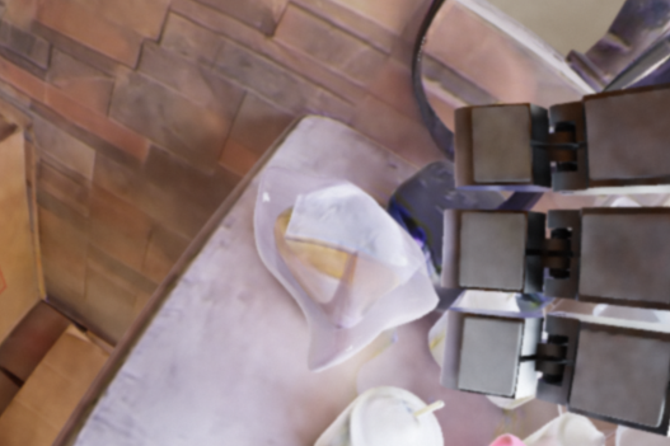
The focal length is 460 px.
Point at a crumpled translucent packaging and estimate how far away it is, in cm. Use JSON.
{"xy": [323, 254], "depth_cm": 20.1}
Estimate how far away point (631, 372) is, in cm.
11.5
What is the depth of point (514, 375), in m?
0.144
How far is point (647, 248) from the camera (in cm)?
11.5
